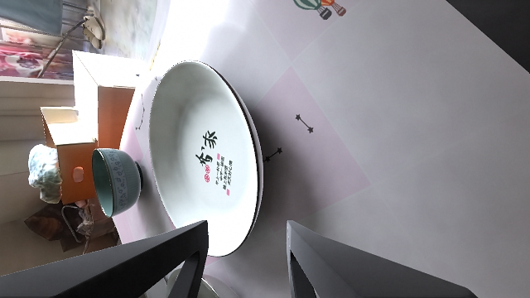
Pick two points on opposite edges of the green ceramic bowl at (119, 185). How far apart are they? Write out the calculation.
Actual size ≈ 9.8 cm
Opposite edges: (111, 149), (125, 210)
Size in the image = √((125 - 111)² + (210 - 149)²) = 63 px
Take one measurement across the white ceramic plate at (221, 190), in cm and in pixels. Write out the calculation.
Actual size ≈ 17.1 cm
Opposite edges: (187, 60), (226, 255)
Size in the image = √((226 - 187)² + (255 - 60)²) = 199 px
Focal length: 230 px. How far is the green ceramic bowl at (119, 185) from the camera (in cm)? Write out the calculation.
Distance from the camera = focal length · actual size / size in the image = 230 · 9.8 / 63 = 35.8 cm
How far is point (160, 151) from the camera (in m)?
0.268
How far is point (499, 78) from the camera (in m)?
0.110
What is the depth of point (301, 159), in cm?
16.3
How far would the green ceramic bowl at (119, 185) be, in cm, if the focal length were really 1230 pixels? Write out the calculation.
Distance from the camera = focal length · actual size / size in the image = 1230 · 9.8 / 63 = 191.3 cm
